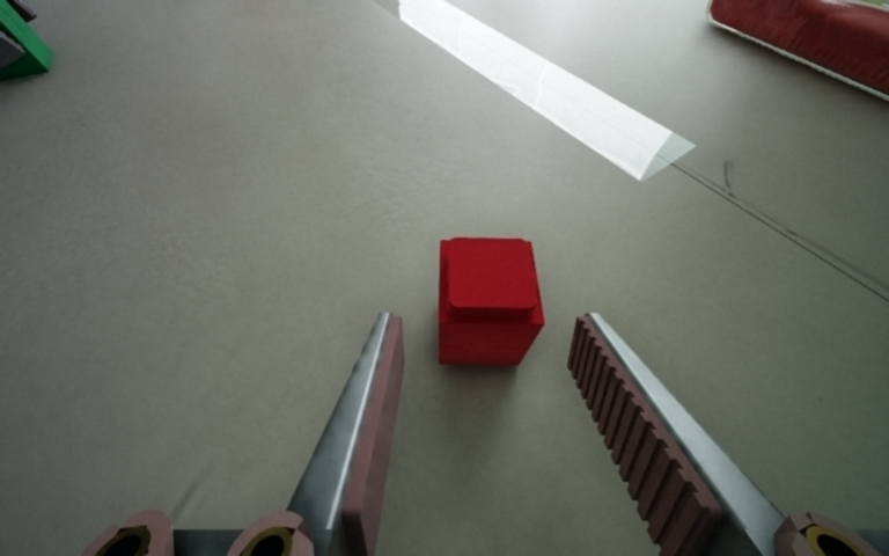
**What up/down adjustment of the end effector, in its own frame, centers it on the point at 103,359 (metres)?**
0.023 down

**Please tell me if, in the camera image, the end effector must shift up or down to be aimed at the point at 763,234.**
up

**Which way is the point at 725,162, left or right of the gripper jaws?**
right

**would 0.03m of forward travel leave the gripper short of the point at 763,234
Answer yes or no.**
yes

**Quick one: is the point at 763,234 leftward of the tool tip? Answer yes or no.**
no

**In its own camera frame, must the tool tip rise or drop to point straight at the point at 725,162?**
up

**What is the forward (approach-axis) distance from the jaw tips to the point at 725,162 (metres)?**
0.115

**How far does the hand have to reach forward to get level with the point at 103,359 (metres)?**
0.015

